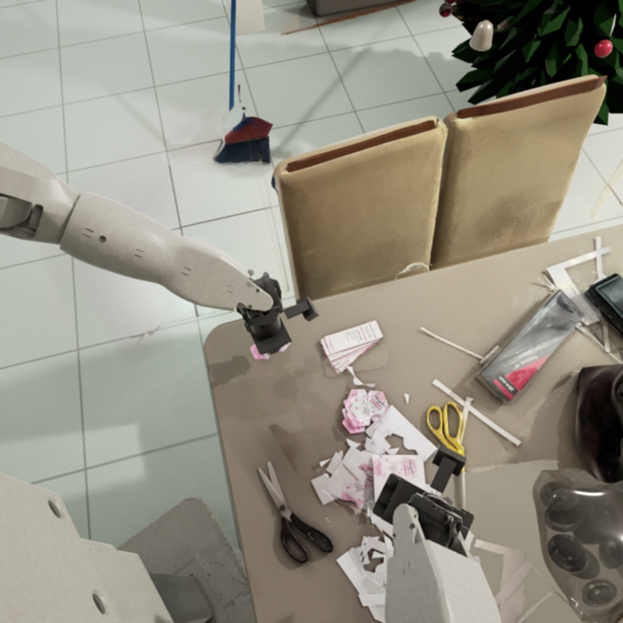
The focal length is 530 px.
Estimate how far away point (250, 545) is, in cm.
97.8
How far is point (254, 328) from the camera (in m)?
0.979
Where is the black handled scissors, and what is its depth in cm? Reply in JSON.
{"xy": [275, 486], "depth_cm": 102.2}
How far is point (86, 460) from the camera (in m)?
1.894
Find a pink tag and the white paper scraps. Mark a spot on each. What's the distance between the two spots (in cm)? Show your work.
Pink tag: pixel (357, 412), depth ≈ 107.7 cm
White paper scraps: pixel (554, 272), depth ≈ 123.0 cm
Difference across the image ≈ 56.0 cm
Depth difference = 123.0 − 107.7 = 15.3 cm
Distance = √(difference across the image² + depth difference²) = √(56.0² + 15.3²) = 58.1 cm
